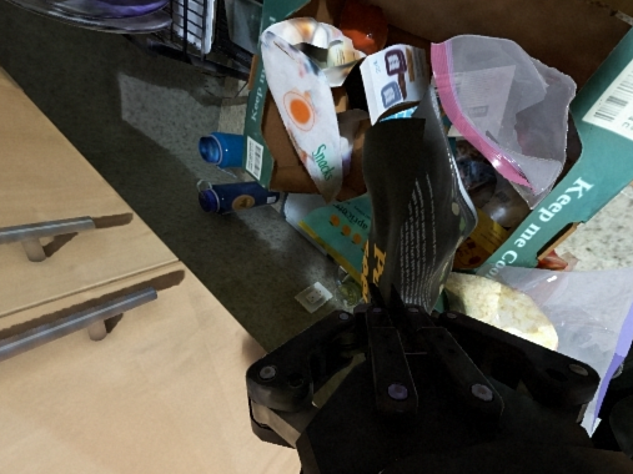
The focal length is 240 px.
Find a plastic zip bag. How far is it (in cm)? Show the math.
Pixel: (515, 137)
Edges: (452, 37), (565, 158)
Size in pixels = √((565 − 452)² + (158 − 37)²) = 166 px
Actual size ≈ 26.9 cm
Distance = focal length × actual size / size in pixels = 240 × 26.9 / 166 = 38.9 cm
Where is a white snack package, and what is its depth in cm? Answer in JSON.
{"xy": [306, 97], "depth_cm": 39.1}
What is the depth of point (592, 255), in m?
0.525
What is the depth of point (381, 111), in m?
0.429
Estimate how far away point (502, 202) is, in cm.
54.2
